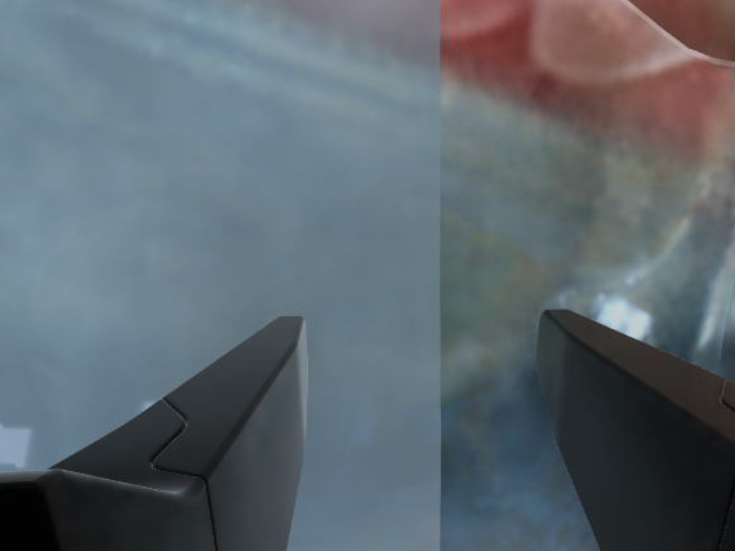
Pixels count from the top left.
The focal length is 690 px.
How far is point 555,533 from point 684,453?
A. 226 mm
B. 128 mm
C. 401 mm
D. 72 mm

D.

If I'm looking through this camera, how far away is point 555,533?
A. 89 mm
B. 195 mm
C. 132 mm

C.

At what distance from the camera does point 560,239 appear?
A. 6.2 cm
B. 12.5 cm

B.

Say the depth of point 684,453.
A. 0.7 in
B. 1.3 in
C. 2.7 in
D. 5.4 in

C.

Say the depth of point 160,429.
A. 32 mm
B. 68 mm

B.

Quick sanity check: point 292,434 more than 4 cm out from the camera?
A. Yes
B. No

A.

